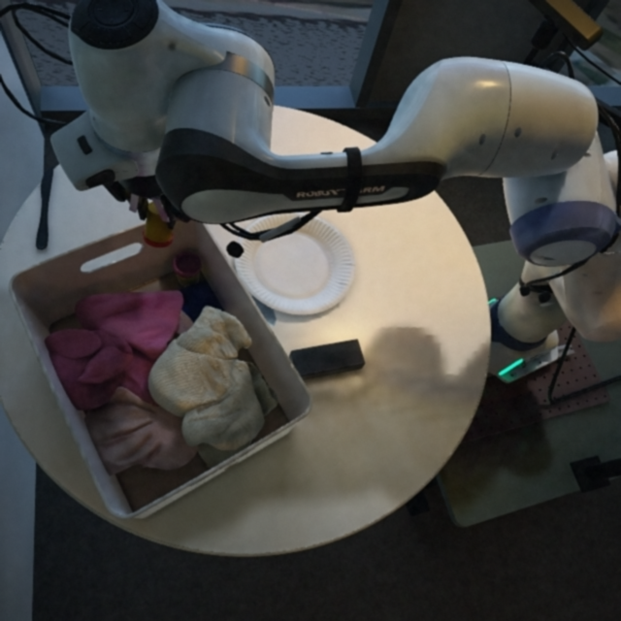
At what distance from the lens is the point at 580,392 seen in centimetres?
118.6

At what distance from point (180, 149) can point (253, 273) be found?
0.553 meters

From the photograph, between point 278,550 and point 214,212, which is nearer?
point 214,212

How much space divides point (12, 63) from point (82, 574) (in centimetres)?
182.7

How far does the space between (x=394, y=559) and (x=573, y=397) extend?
0.978 m

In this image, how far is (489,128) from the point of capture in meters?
0.479

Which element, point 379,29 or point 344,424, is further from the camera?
point 379,29

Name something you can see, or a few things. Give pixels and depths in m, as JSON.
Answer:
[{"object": "pink tub lid", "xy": [182, 260], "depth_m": 0.907}, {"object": "black eraser block", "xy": [337, 355], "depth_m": 0.907}, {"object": "pink cloth", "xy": [111, 348], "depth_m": 0.745}, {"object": "cream towel", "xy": [218, 395], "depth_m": 0.769}, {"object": "black plastic table knife", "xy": [43, 244], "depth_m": 0.935}]

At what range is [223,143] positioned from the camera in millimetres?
429

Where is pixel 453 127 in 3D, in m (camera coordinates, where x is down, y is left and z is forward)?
(-0.165, -0.129, 0.471)

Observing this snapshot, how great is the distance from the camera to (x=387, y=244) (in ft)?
3.478

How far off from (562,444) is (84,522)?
4.833ft

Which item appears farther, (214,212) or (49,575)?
(49,575)

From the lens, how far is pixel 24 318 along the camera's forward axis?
716 millimetres

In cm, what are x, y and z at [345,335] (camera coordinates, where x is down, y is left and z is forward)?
(4.5, -6.5, 95.8)

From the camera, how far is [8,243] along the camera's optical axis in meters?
0.931

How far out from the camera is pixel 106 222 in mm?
979

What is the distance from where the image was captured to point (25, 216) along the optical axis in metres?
0.958
